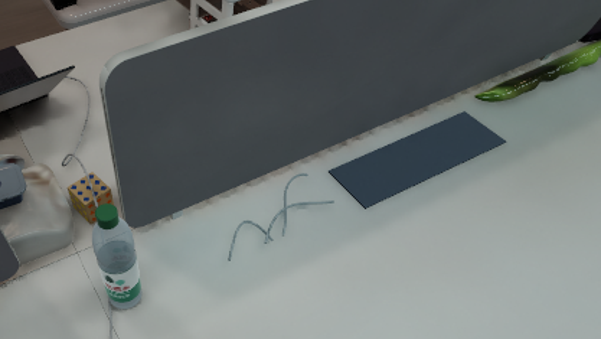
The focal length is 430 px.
the spot at pixel 555,116 depth ... 120cm.
which nearer the spot at pixel 260,121 vs the spot at pixel 117,100 ... The spot at pixel 117,100.
the clear plastic bottle at 111,256 distance to camera ... 51cm.
closer to viewer the spot at pixel 162,176 vs the spot at pixel 261,217 ... The spot at pixel 162,176.
the spot at pixel 244,91 camera distance ... 68cm.
the spot at pixel 247,198 range from camera ... 85cm.
